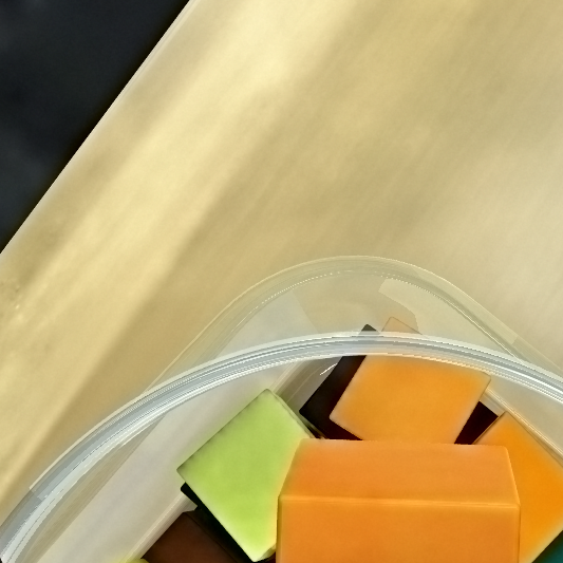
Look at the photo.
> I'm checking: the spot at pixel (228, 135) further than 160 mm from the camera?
Yes.
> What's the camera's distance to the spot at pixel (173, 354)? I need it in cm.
Maybe 38.2 cm.
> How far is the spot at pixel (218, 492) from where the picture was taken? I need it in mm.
It's 296 mm away.
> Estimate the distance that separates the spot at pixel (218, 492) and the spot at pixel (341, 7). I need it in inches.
About 6.2 in.
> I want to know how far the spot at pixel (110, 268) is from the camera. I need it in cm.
The spot at pixel (110, 268) sits about 38.7 cm away.
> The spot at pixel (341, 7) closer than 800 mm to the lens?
Yes.
